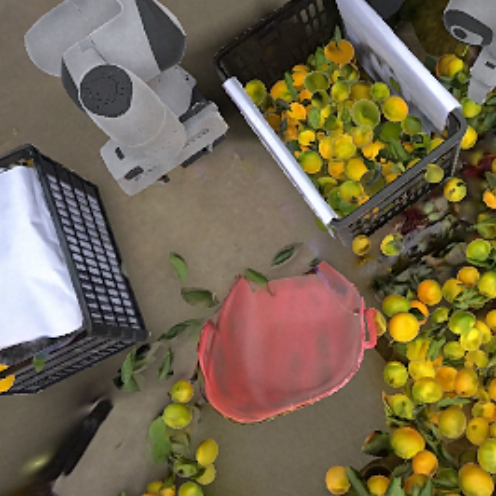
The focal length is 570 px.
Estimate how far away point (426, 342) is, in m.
1.283
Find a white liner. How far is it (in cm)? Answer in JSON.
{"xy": [280, 150], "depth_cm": 121.2}
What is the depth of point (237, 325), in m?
1.404
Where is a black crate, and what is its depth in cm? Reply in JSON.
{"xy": [288, 10], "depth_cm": 129.7}
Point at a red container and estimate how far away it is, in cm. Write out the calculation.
Position in the image: (265, 347)
Endpoints: (227, 419), (335, 268)
Size in pixels = sqrt((335 - 227)**2 + (419 - 268)**2) = 186 px
Real size ~ 43.8 cm
Distance from the camera = focal length * real size / size in pixels = 570 * 43.8 / 186 = 134.2 cm
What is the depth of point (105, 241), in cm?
146.9
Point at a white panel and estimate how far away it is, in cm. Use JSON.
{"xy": [373, 51], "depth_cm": 135.7}
